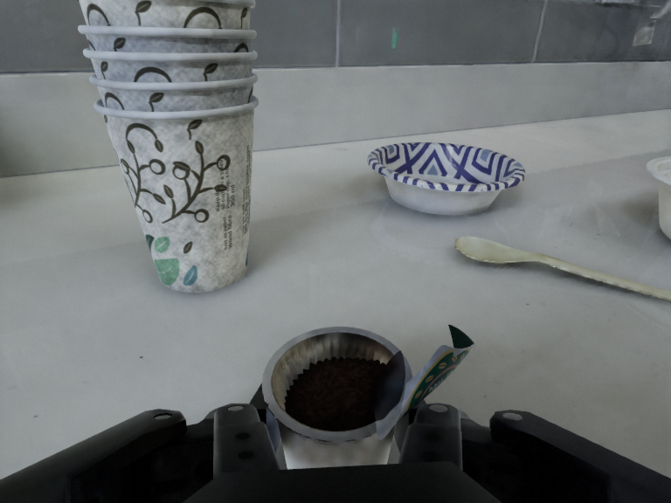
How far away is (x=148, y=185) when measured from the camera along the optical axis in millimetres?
233

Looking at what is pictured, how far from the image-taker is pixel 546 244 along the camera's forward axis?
34.6cm

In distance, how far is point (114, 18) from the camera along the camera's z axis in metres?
0.193

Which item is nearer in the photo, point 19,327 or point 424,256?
point 19,327

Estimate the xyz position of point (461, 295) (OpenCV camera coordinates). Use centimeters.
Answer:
(8.2, 2.9, 27.7)

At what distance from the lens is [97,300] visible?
26.3cm

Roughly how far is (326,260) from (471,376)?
13.8 cm

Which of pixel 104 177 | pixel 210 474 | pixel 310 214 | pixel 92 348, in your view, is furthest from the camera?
pixel 104 177

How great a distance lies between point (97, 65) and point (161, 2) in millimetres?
49

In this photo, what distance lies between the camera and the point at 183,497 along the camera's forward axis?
0.109m

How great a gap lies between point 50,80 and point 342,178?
32.5cm

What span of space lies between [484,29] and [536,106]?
0.191m

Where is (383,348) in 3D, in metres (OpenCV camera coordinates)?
(0.017, 0.035, 0.155)

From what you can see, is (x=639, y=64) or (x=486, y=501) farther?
(x=639, y=64)

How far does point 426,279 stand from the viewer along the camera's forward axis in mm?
295

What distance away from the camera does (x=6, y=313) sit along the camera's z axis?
251mm

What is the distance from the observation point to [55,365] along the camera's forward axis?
0.700 ft
